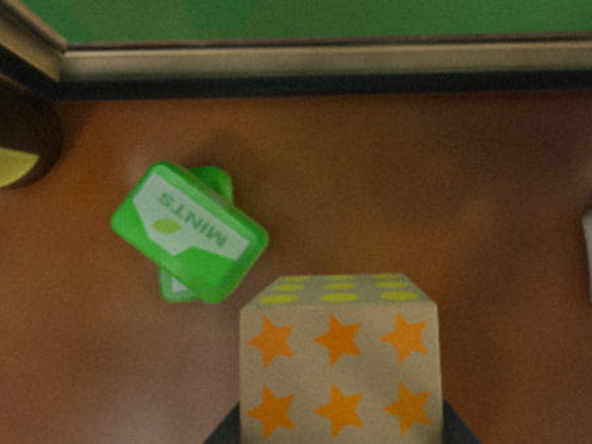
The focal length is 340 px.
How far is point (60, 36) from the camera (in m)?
0.207
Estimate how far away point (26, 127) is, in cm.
21.8
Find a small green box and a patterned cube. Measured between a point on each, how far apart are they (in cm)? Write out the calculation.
Small green box: pixel (216, 228), depth ≈ 20.4 cm
Patterned cube: pixel (366, 385), depth ≈ 9.2 cm
Gap in the image plane ≈ 8.6 cm
Depth gap = 20.4 - 9.2 = 11.2 cm
Total distance = √(gap in the image plane² + depth gap²) = √(8.6² + 11.2²) = 14.1 cm
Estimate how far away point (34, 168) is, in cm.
23.2
